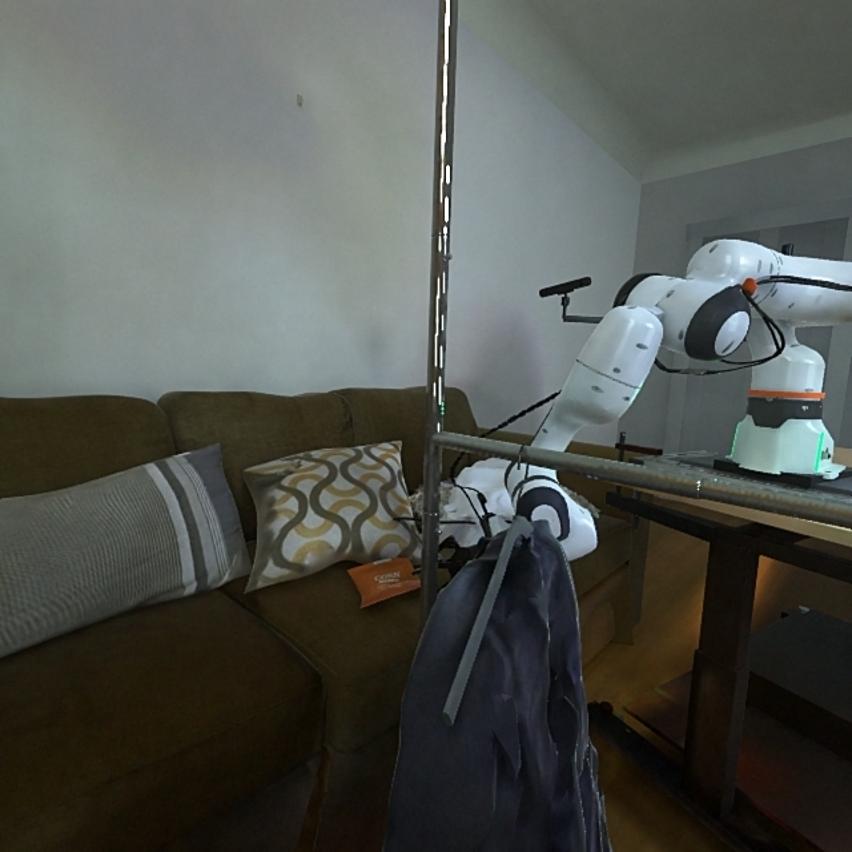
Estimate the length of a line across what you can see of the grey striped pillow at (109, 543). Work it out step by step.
True size ≈ 26.5 cm
Opposite edges: (93, 480), (127, 610)
Size in pixels = √((127 − 93)² + (610 − 480)²) = 134 px
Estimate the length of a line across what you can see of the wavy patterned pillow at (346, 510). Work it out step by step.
True size ≈ 37.3 cm
Opposite edges: (257, 525), (409, 500)
Size in pixels = √((409 − 257)² + (525 − 500)²) = 154 px
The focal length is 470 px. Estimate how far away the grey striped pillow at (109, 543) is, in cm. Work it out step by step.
Distance from the camera = focal length × true size ÷ size in pixels = 470 × 26.5 ÷ 134 = 92.9 cm
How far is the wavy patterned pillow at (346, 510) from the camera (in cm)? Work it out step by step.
Distance from the camera = focal length × true size ÷ size in pixels = 470 × 37.3 ÷ 154 = 113.8 cm
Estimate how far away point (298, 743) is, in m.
0.723
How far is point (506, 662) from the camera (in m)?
0.446
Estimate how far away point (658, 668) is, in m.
1.548
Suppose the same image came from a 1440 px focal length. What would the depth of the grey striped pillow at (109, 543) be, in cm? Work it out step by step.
Distance from the camera = focal length × true size ÷ size in pixels = 1440 × 26.5 ÷ 134 = 284.8 cm
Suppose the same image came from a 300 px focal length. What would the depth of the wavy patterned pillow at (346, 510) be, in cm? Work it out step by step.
Distance from the camera = focal length × true size ÷ size in pixels = 300 × 37.3 ÷ 154 = 72.7 cm
